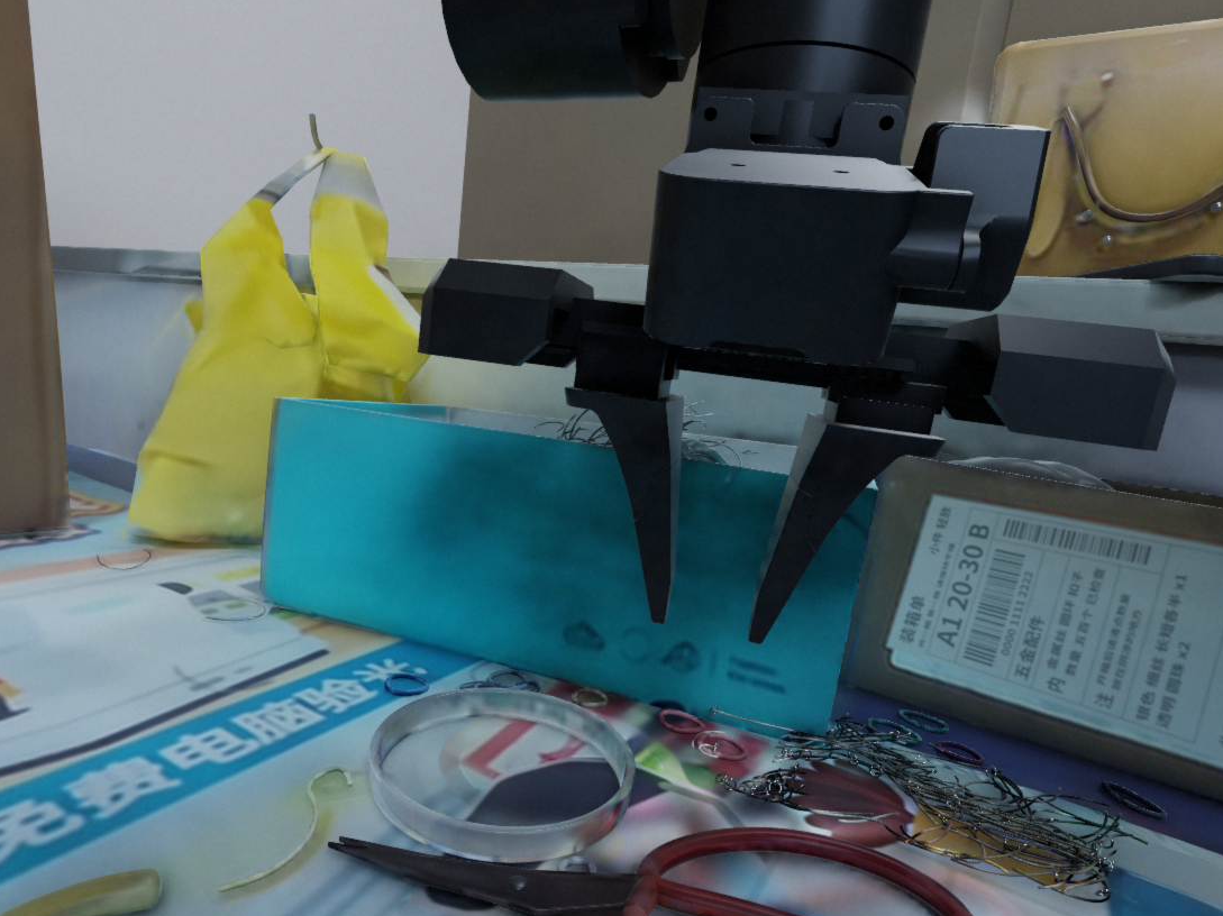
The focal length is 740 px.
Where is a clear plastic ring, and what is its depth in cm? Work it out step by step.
Pixel: (523, 785)
Edge pixels: (369, 775), (635, 775)
Apparent span = 635 − 369 = 266 px
Physical span ≈ 8.2 cm
Depth = focal length × physical span ÷ apparent span = 740 × 8.2 ÷ 266 = 22.8 cm
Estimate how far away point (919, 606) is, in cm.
33.7
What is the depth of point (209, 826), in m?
0.206
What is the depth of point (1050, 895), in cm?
21.4
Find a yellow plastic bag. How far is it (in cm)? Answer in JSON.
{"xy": [219, 420], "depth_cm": 45.6}
